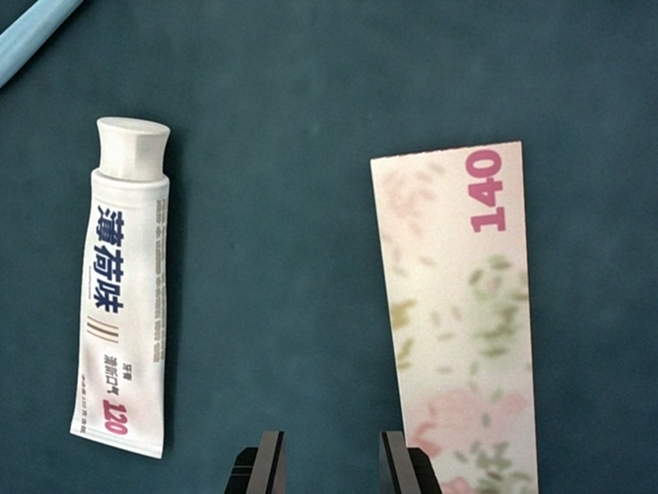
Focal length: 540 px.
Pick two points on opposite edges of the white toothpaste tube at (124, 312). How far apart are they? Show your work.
Actual span ~ 4.3 cm
Endpoints: (81, 309), (166, 315)
Span in the image = sqrt((166 - 81)**2 + (315 - 309)**2) = 85 px
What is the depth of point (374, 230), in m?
0.260
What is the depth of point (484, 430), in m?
0.244
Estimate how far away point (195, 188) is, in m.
0.266
